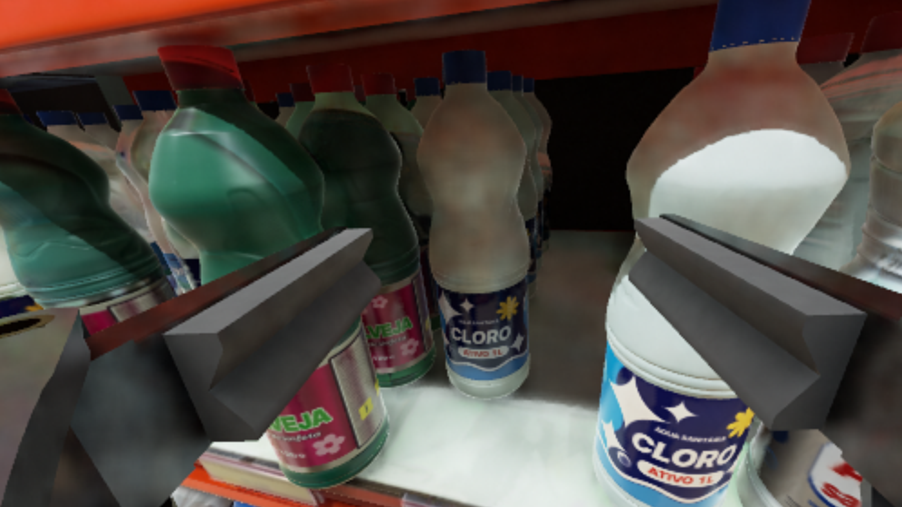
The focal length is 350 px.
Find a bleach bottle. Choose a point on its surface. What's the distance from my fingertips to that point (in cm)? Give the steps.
Where the fingertips would meet: pixel (502, 240), depth ≈ 11.9 cm
Bleach bottle: pixel (459, 151), depth ≈ 20.6 cm
Ahead = object depth − fingertip depth = 20.6 − 11.9 = 8.7 cm
Right of the fingertips ≈ -2.4 cm
Down from the fingertips ≈ -6.3 cm
Distance = √(ahead² + right² + down²) = √(8.7² + (-2.4)² + (-6.3)²) = 11.0 cm
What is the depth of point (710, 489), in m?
0.178
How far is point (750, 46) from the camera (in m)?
0.116
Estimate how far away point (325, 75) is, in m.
0.224
